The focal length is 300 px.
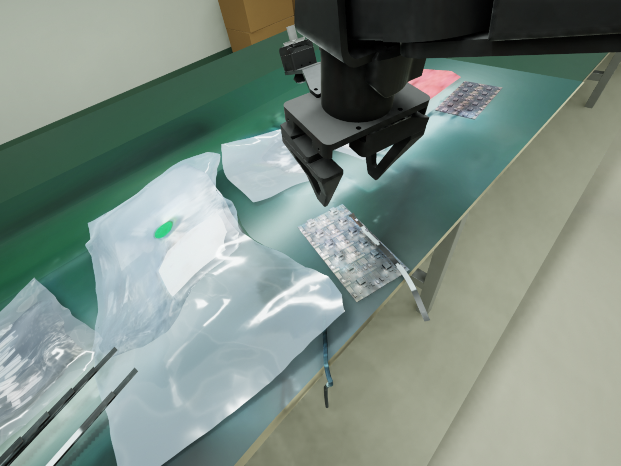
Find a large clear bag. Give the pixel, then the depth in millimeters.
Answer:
(202, 280), 294 millimeters

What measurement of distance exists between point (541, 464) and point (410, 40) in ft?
3.61

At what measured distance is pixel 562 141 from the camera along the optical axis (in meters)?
1.63

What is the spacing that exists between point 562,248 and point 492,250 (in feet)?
0.85

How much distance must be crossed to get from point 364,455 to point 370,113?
37.39 inches

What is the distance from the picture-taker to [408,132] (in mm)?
250

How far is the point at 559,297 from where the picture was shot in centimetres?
106.9

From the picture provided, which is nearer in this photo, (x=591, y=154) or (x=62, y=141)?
(x=62, y=141)

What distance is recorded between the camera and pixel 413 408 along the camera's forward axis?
2.948 feet

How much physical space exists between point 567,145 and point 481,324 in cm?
123.9

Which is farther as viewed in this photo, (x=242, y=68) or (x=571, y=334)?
(x=571, y=334)

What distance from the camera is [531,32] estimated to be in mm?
109

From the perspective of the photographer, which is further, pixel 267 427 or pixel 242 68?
pixel 242 68

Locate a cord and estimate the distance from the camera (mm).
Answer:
(325, 355), 281 mm

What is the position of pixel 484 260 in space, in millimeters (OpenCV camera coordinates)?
(698, 110, 1203)

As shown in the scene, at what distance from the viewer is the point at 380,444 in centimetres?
85.2

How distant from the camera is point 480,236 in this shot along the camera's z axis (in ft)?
4.21

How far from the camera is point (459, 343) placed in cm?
100.6

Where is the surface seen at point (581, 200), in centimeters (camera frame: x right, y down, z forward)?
(121.6, -14.5, 134.5)
